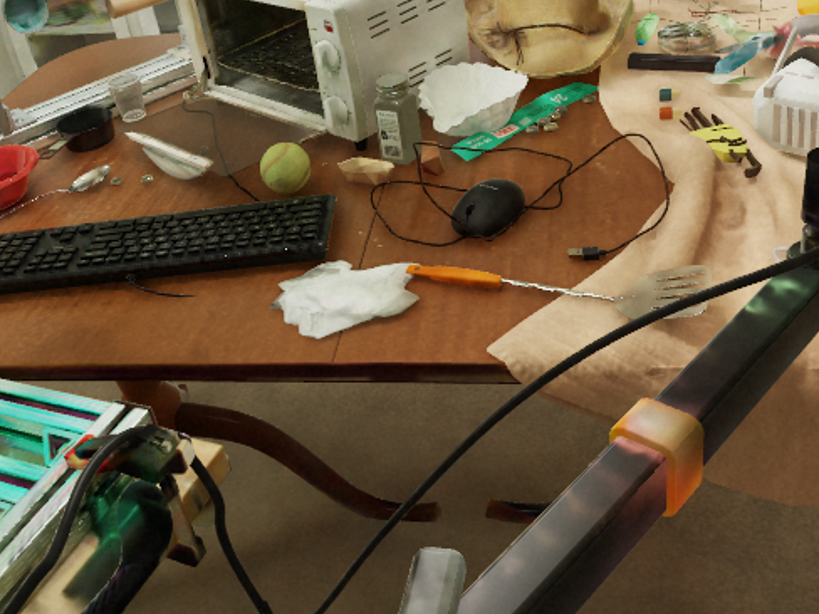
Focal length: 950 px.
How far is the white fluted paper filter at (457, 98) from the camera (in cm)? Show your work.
Actual size ~ 12.9 cm
Edges: (419, 98), (518, 98)
Size in pixels = 518 - 419 = 99 px
Distance = focal length * actual size / size in pixels = 950 * 12.9 / 99 = 123.8 cm
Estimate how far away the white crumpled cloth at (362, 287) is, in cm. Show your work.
Actual size ~ 13.9 cm
Edges: (283, 312), (409, 273)
Size in pixels = sqrt((409 - 283)**2 + (312 - 273)**2) = 132 px
Distance = focal length * actual size / size in pixels = 950 * 13.9 / 132 = 100.0 cm
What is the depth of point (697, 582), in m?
1.534
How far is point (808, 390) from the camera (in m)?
0.788
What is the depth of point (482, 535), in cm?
168.4
